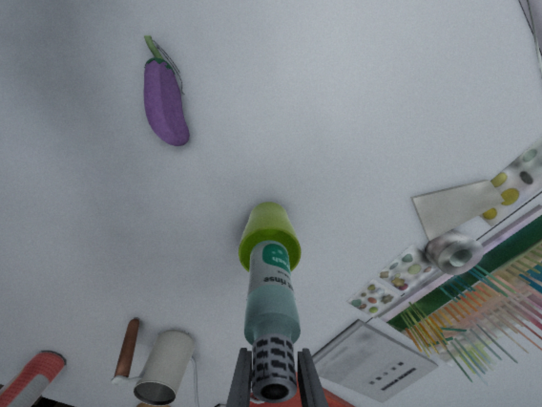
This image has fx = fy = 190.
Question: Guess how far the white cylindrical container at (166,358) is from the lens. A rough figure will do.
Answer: 35 cm.

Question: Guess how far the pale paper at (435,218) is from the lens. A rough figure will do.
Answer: 30 cm.

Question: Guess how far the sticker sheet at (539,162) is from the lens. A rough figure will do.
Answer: 28 cm.

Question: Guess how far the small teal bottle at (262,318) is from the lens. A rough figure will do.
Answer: 13 cm.

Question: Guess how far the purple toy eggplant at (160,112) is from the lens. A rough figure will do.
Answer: 21 cm.

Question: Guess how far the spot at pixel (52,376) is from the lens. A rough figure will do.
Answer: 40 cm.

